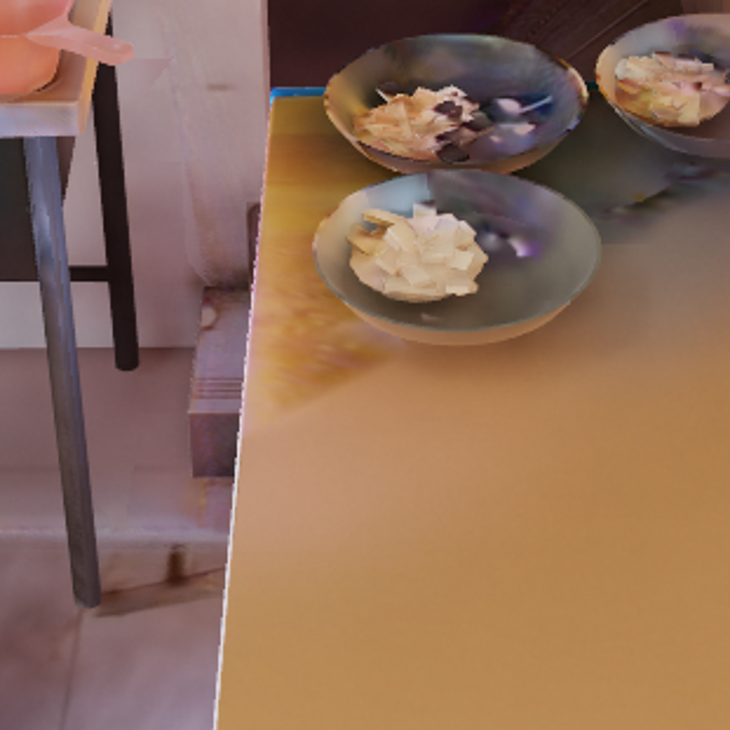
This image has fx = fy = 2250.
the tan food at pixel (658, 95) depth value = 7.2 ft
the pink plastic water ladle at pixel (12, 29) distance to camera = 8.1 ft
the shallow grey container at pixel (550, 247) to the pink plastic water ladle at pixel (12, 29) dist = 2.5 ft
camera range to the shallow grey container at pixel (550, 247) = 6.6 ft
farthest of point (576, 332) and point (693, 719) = Point (576, 332)
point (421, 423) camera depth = 6.1 ft
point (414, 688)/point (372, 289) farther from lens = Point (372, 289)
